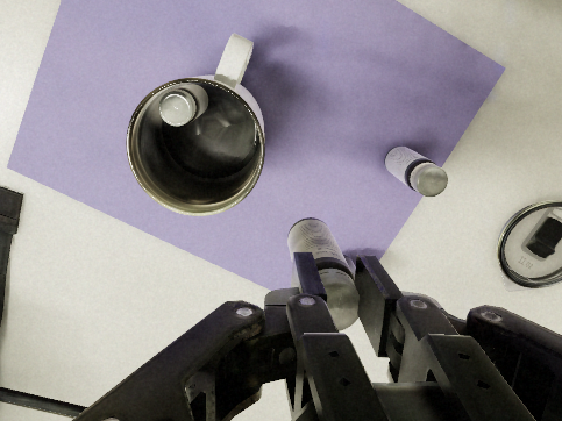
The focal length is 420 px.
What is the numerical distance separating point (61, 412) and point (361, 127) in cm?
42.6

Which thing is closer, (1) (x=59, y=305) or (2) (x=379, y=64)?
(2) (x=379, y=64)

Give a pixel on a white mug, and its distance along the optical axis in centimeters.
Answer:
(189,175), 34.3 centimeters

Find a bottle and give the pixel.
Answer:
(397, 163)

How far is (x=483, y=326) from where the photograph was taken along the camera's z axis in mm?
117

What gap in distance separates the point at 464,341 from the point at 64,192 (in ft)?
1.155

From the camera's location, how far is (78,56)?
327mm

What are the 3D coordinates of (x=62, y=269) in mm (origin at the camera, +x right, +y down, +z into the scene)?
(-205, 55, 387)

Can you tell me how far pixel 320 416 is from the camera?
7.9 cm

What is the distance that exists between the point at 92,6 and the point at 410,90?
0.835ft

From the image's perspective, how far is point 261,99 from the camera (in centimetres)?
34.5

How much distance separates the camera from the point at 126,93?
1.109 feet

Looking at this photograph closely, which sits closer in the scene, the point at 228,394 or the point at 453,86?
the point at 228,394

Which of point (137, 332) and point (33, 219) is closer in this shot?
point (33, 219)

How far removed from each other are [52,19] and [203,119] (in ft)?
0.446

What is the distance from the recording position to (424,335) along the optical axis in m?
0.108

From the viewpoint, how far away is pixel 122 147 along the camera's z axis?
0.351 meters

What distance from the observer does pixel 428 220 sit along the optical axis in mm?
388

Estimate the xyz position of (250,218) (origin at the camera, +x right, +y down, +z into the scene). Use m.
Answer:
(-0.028, 0.007, 0.376)
